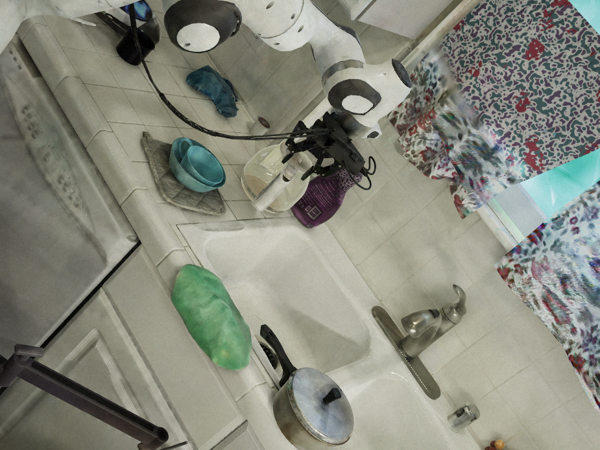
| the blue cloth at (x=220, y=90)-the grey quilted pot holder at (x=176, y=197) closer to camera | the grey quilted pot holder |
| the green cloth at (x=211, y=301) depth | 1.55 metres |
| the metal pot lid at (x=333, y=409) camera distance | 1.50 metres |
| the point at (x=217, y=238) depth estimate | 1.77 metres |
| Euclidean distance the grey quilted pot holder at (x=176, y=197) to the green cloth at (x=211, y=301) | 0.28 metres |
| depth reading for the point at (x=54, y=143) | 1.76 metres |
